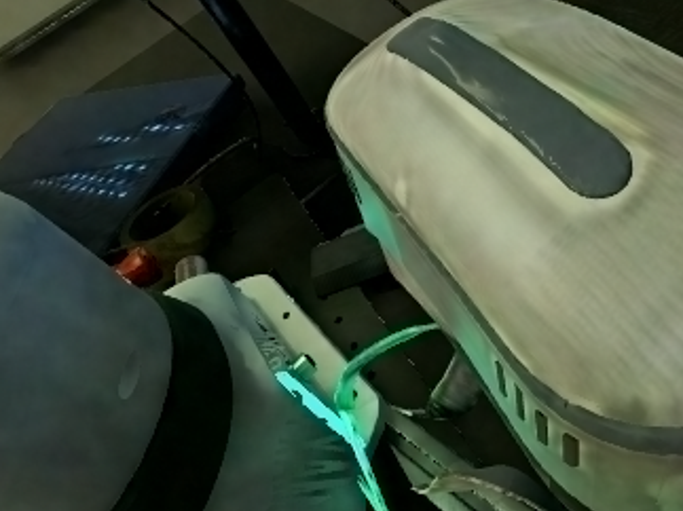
- Camera distance of the white rounded appliance at pixel (597, 199)? Give it in cm. Just the number.
= 11.0
- From this vantage point, how far off is the spot at (172, 64)? Give it in cm. Just the number.
= 89.9
- which one closer to camera, the spot at (612, 336) or the spot at (26, 391)?
= spot at (612, 336)
- Estimate the camera's range to the spot at (407, 490). Give it in cm. Just the number.
= 27.9
